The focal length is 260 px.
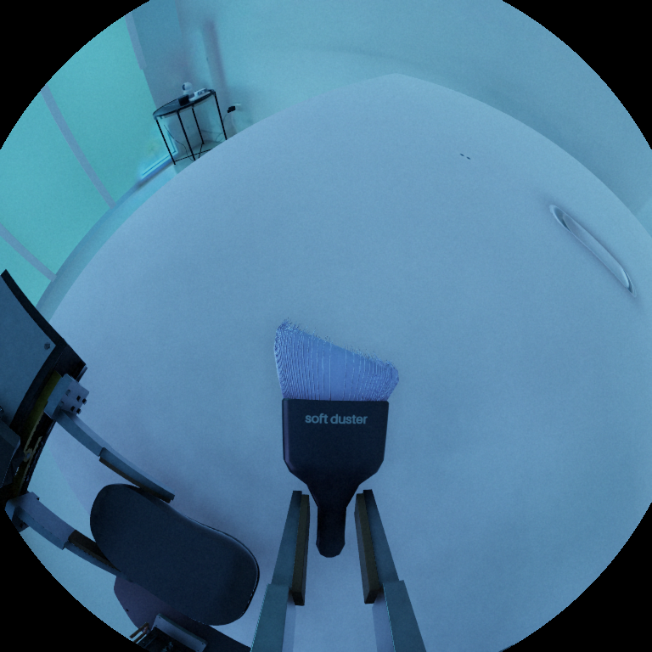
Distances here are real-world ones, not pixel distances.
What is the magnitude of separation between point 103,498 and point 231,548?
0.079 metres

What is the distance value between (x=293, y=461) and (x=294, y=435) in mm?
11

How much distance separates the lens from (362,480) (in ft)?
0.292

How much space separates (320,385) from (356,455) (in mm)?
31

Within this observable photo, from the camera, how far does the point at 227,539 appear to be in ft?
0.290

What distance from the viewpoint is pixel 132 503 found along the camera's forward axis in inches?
3.29

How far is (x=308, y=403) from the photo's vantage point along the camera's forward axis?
0.095 m

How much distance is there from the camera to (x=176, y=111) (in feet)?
3.304

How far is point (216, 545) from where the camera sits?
0.267 ft

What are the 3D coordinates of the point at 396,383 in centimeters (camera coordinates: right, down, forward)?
(2.9, 2.4, 10.3)

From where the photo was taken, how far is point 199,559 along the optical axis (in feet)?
0.243

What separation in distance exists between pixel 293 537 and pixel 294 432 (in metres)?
0.041

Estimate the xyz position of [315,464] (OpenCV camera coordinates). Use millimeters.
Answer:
(-4, 53, 88)

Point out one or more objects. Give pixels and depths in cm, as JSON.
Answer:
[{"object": "black computer mouse", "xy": [219, 569], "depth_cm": 7.3}, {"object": "small black brush", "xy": [358, 392], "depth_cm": 10.0}, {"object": "side table", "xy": [180, 109], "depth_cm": 100.5}]

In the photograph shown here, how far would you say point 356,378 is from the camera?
0.100m
